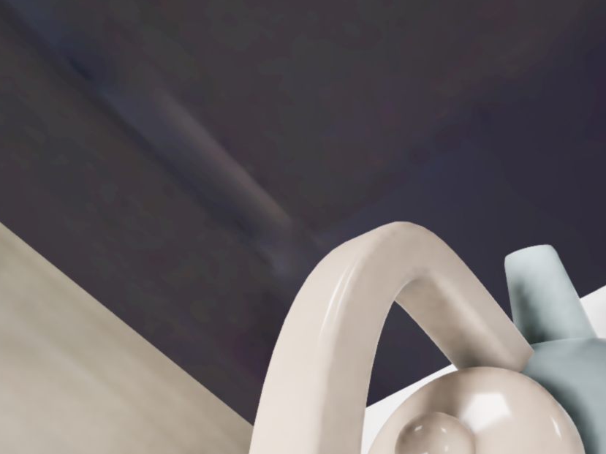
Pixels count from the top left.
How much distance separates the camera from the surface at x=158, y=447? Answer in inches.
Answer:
Somewhere near 9.4 in.
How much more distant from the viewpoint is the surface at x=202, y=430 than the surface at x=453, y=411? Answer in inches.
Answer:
by 5.5 in
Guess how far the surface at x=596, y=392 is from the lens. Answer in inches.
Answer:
Depth: 4.8 in.
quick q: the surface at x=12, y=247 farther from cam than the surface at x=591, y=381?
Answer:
Yes.
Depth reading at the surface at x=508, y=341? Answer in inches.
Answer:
About 5.5 in.
